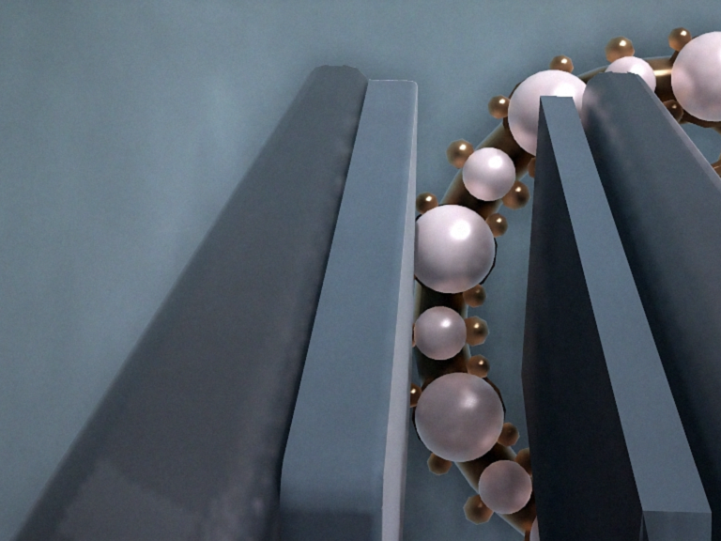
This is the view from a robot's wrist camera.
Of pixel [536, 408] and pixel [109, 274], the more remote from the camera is pixel [109, 274].
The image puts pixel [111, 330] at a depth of 100 millimeters.
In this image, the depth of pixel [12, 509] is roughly 101 millimeters.
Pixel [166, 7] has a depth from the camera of 100 millimeters.
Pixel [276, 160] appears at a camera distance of 56 millimeters.
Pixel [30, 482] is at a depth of 101 millimeters.
